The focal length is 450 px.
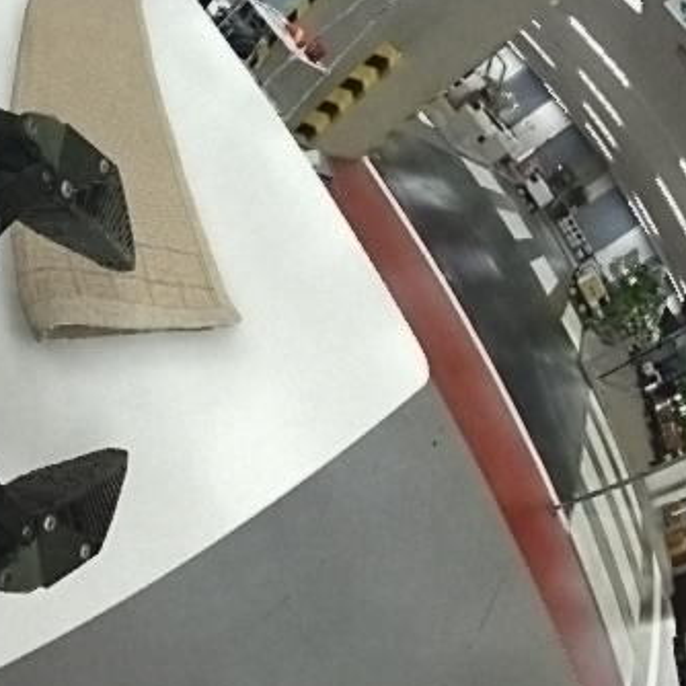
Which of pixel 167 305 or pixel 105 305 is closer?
pixel 105 305

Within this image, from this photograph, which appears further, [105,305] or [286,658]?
[286,658]

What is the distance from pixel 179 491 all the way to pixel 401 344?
1.083 ft

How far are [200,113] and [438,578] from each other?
175.2cm

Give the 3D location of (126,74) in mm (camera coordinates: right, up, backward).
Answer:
(-217, 275, -366)

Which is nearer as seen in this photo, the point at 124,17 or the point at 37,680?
the point at 124,17

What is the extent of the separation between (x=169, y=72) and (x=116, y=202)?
0.42m

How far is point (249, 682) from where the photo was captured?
90.2cm

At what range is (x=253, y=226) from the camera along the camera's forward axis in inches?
16.52

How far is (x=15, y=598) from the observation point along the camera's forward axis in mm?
152

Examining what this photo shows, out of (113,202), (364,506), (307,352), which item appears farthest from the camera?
(364,506)

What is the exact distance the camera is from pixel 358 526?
1434 millimetres

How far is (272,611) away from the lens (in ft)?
3.47

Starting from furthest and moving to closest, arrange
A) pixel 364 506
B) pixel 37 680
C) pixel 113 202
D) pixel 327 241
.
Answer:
pixel 364 506
pixel 37 680
pixel 327 241
pixel 113 202

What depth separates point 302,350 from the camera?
39.1 centimetres

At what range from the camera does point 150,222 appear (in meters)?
0.31

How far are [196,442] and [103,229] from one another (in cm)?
17.5

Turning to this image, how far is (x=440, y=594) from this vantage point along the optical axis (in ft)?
5.15

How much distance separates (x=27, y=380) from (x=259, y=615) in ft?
3.53

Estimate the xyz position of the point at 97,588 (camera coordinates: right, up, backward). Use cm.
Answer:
(-12.4, -13.1, -18.6)

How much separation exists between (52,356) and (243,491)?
0.490 ft

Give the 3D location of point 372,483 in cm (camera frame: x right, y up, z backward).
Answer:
(11.3, -51.0, -158.4)

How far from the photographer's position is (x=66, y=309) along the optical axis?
0.22 m
